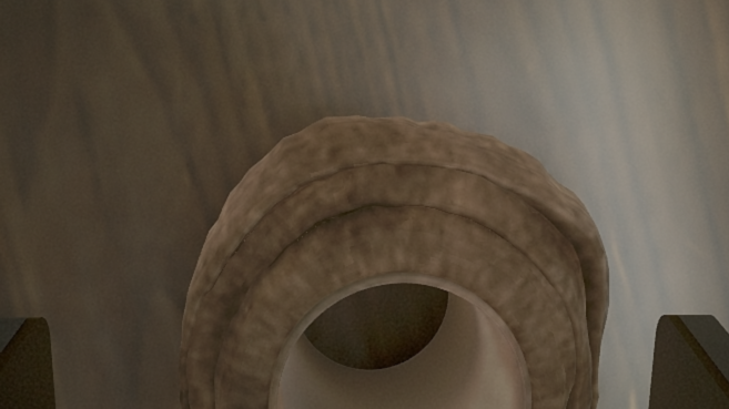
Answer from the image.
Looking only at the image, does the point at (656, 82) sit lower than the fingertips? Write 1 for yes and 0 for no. 0
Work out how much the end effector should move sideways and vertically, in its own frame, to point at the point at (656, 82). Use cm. 6.3 cm right, then 2.8 cm up
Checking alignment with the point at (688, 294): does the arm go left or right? right
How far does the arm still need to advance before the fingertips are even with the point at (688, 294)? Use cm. 5.8 cm
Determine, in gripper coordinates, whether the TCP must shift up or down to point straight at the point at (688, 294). down
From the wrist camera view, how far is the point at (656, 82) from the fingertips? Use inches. 3.8 in
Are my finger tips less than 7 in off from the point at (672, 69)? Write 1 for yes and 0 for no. 1
